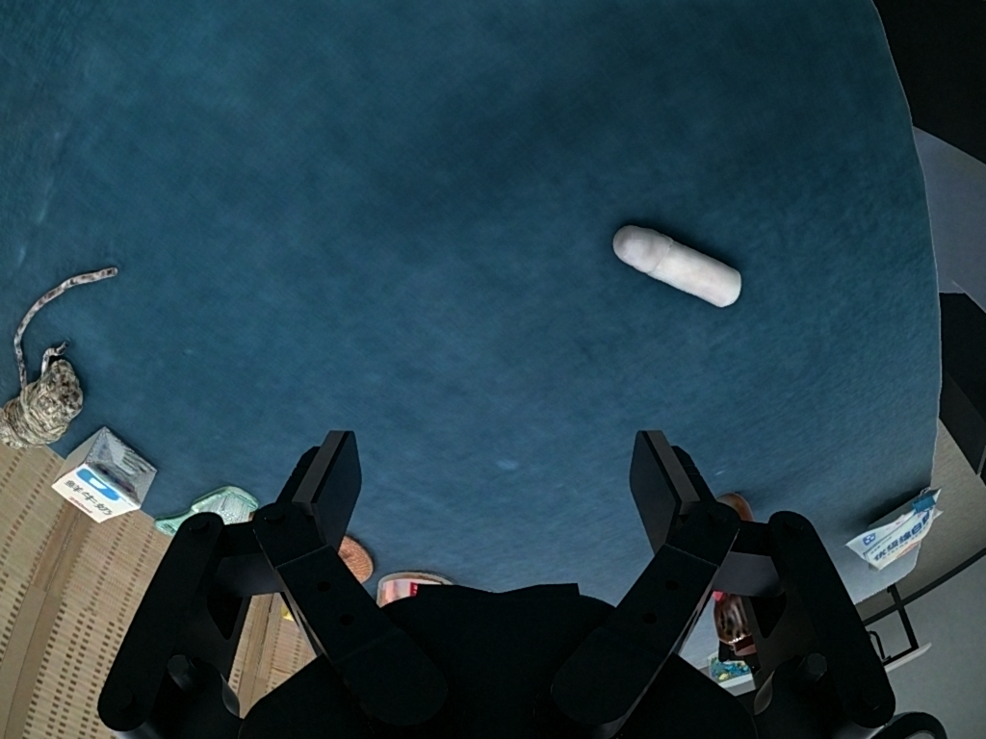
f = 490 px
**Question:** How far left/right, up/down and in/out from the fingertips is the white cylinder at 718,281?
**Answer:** right: 4.6 inches, up: 1.3 inches, forward: 4.0 inches

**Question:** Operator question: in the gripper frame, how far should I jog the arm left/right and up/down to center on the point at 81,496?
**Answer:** left: 15.1 inches, down: 6.2 inches

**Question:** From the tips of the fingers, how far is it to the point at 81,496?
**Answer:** about 17.0 inches

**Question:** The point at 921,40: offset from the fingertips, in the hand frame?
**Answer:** right: 12.5 inches, up: 8.9 inches, forward: 6.0 inches

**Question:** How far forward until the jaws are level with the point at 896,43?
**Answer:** about 7.4 inches

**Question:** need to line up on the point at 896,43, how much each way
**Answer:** right: 12.7 inches, up: 9.1 inches

